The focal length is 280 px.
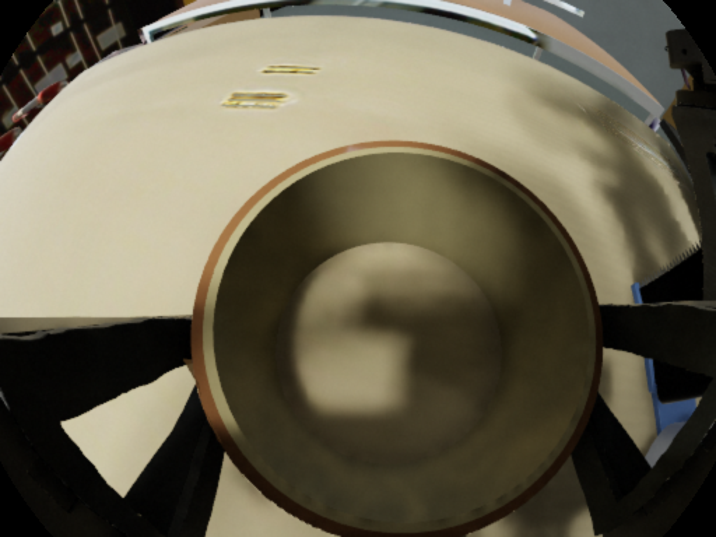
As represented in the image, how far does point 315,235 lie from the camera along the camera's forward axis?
0.269ft

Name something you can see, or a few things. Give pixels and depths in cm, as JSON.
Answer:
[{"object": "brown tape roll", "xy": [485, 467], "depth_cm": 4.6}]

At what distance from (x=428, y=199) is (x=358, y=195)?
0.02 meters

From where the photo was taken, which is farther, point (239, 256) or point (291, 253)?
point (291, 253)

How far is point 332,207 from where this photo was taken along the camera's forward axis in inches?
2.99

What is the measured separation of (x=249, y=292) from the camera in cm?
6.3

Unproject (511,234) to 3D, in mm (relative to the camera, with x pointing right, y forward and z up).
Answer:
(42, 68, 9)

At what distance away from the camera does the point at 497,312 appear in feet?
0.29

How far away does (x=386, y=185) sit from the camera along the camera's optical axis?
0.07 metres

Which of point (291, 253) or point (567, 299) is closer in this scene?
point (567, 299)

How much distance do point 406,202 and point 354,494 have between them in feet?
0.25

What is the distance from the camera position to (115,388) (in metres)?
0.03

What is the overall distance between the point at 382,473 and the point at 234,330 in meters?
0.05

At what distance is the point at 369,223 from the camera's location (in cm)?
9.0

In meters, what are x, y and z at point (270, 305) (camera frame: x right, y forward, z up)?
(-0.025, 0.078, -0.011)

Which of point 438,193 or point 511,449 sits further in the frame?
point 438,193

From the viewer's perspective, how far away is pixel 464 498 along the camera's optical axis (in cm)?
3.6
